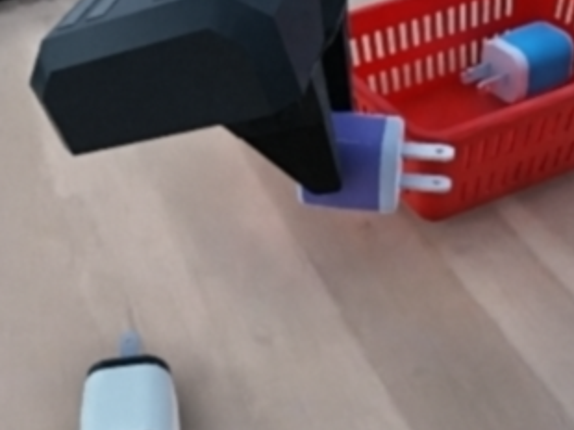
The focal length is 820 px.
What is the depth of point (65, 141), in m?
0.189
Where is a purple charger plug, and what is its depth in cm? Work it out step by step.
Pixel: (371, 149)
Edge pixels: (371, 211), (382, 114)
Span in pixels = √((382 - 371)² + (211 - 114)²) = 98 px
Real span ≈ 3.2 cm
Depth = focal length · real span / span in pixels = 820 · 3.2 / 98 = 26.8 cm
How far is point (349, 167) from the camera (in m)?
0.264
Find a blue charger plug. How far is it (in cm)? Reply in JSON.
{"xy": [521, 67], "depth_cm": 38.0}
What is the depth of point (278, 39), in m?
0.162
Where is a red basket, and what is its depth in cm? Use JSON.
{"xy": [489, 138], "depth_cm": 31.4}
